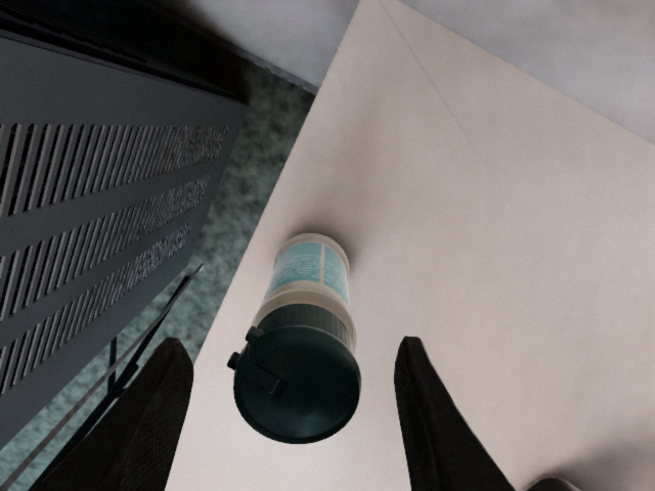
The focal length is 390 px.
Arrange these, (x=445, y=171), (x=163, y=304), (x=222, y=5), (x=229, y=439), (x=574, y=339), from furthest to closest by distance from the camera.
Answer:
(x=163, y=304) → (x=222, y=5) → (x=229, y=439) → (x=574, y=339) → (x=445, y=171)

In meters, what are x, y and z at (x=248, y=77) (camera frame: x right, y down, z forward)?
(-0.178, -0.379, 0.868)

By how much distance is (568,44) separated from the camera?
13.2 centimetres

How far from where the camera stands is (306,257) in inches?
6.47

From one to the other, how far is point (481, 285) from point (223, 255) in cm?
86.1

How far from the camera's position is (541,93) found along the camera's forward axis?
17.8 cm

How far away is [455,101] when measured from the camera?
17.9 centimetres

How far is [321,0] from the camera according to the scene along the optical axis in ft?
0.719

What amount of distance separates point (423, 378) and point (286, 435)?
0.042 meters

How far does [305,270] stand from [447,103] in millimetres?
104

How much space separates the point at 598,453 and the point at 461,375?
0.107 m

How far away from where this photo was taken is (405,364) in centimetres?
11.3

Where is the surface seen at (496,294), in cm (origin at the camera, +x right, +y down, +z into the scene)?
(9.1, 2.6, 20.8)

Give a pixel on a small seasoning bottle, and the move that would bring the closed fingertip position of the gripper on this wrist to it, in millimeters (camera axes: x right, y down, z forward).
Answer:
(287, 398), offset (0, 6, -22)

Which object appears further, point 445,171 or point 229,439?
point 229,439

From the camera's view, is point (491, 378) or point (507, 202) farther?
point (491, 378)

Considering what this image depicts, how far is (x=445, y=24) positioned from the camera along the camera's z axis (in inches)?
6.55

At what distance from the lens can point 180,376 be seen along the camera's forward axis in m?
0.120
